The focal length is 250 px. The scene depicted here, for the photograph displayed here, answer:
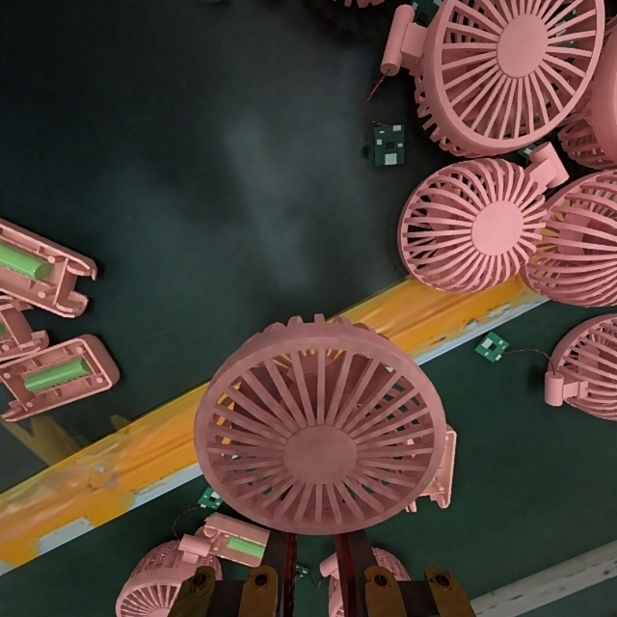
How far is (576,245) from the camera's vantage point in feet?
0.516

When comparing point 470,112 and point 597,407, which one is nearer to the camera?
point 470,112

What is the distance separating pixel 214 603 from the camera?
0.256ft

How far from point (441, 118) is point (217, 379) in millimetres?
178

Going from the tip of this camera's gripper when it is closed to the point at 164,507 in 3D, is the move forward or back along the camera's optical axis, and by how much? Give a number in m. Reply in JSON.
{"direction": "forward", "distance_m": 0.118}

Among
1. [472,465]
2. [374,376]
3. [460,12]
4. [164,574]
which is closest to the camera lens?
[374,376]

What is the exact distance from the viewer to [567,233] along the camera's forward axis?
173 mm

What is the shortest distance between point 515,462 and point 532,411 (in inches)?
2.50

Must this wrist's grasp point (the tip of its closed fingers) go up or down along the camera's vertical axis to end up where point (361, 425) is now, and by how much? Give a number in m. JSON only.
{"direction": "up", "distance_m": 0.070}

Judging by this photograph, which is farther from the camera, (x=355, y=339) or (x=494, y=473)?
(x=494, y=473)

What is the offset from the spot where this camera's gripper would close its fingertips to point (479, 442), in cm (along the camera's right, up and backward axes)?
(17.1, -2.6, -11.9)

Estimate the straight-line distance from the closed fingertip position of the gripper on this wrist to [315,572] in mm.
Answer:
254

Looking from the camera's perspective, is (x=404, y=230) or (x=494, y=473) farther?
(x=494, y=473)

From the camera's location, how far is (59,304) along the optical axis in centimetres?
18.0

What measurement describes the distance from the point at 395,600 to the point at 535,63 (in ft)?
0.793

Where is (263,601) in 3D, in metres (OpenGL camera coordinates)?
(-0.013, -0.086, -0.074)

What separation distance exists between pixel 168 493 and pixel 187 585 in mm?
224

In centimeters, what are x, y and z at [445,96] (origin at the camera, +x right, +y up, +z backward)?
(7.5, 11.5, -13.7)

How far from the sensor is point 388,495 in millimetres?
98

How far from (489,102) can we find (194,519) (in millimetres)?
418

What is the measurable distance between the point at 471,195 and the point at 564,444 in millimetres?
295

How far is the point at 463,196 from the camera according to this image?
19.1 cm

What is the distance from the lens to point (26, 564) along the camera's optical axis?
26.8 cm

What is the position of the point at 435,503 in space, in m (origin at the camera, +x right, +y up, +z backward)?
(0.140, -0.215, -0.278)

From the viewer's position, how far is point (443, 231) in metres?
0.158

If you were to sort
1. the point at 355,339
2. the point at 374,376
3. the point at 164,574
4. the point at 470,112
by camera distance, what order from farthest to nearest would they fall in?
the point at 164,574
the point at 470,112
the point at 374,376
the point at 355,339

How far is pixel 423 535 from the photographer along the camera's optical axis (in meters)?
0.290
